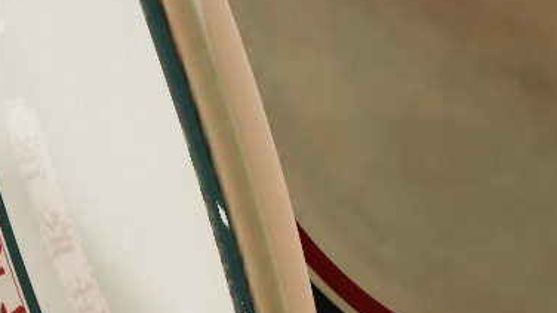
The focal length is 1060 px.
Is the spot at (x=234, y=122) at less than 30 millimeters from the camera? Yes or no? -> no
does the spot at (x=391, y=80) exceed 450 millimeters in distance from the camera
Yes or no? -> no
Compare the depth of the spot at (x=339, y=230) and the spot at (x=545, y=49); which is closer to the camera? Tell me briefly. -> Should be the spot at (x=545, y=49).
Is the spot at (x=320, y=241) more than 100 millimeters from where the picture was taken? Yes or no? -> yes
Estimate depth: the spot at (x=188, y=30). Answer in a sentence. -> The camera is 68 millimeters from the spot at (x=188, y=30).
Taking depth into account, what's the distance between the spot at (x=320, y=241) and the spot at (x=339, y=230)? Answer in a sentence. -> I get 6 millimeters.
